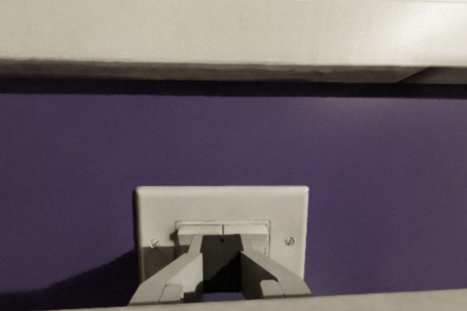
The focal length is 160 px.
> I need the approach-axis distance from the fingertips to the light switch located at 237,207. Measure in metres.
0.03 m
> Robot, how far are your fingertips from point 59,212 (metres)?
0.12 m
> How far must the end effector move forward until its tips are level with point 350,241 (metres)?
0.04 m
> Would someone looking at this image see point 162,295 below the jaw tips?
yes
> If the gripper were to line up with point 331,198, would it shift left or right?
right
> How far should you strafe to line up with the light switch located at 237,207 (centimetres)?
1 cm right
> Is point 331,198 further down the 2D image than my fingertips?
no
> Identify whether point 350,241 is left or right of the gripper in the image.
right
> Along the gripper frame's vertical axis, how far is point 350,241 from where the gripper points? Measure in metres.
0.02 m down
